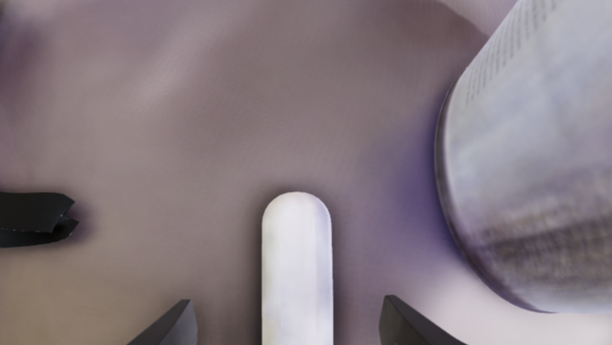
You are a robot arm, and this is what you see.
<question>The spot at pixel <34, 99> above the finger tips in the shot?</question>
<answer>yes</answer>
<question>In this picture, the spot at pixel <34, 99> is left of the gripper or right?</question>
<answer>left</answer>
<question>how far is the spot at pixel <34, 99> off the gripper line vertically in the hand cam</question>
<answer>up: 51 mm</answer>
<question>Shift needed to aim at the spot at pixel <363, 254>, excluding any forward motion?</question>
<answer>right: 28 mm / up: 1 mm</answer>
